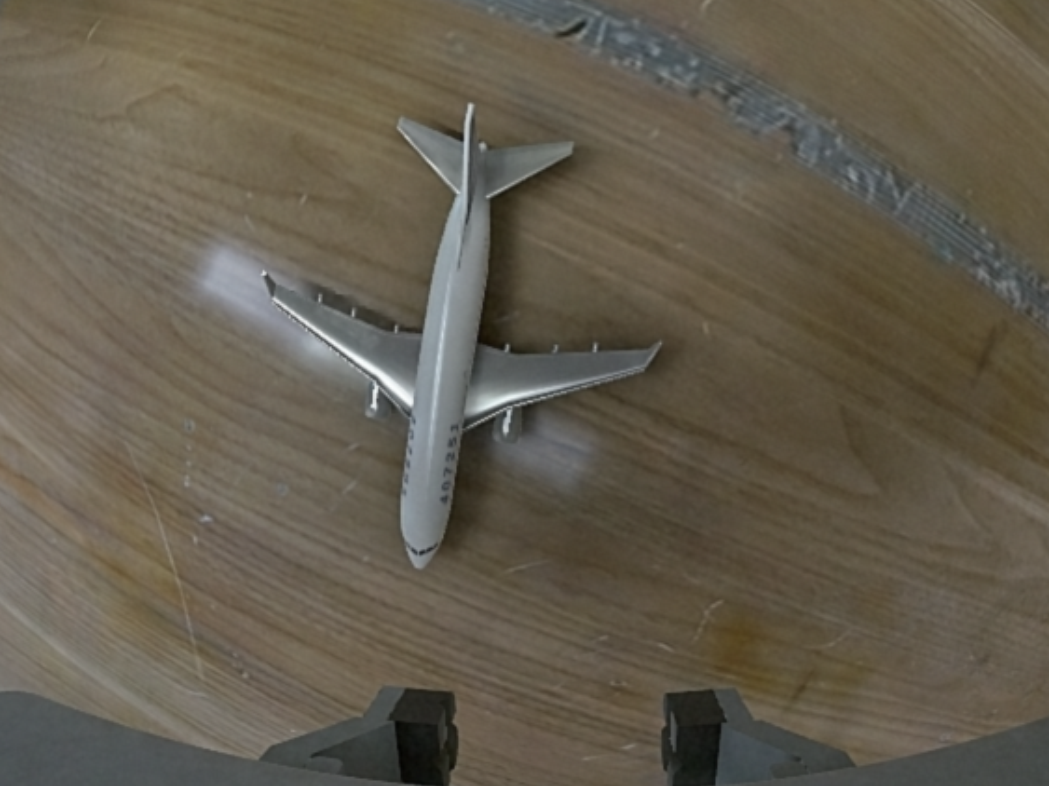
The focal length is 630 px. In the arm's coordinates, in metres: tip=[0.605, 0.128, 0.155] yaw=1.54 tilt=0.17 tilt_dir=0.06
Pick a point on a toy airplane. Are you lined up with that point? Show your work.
Toy airplane: pixel (436, 403)
Spot straight below the gripper: (560, 538)
Error right in the image ≈ -0.038 m
Error up in the image ≈ 0.053 m
Image right, in the arm's axes = (cos(yaw), sin(yaw)) = (cos(1.54), sin(1.54)) = (0.031, 1.000)
Image up, in the arm's axes = (-sin(yaw), cos(yaw)) = (-1.000, 0.031)
Move = error right · image right + error up · image up = -0.038 · (0.031, 1.000) + 0.053 · (-1.000, 0.031) = (-0.054, -0.036) m
Target = tip + move = (0.605, 0.128) + (-0.054, -0.036) = (0.551, 0.092) m
Distance to move = √((-0.054)² + (-0.036)²) = 0.065 m
Lined up (within 0.02 m)? 0.065 ≥ 0.02, so no
